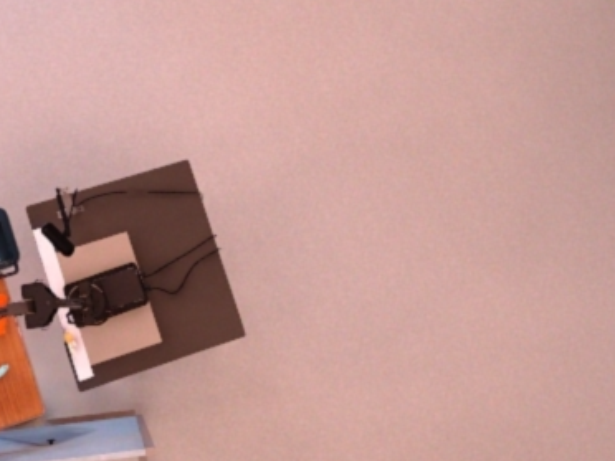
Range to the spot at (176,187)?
2.31 m
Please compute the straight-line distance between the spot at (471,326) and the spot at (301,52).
1.25 m
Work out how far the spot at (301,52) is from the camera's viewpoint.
3.21 m
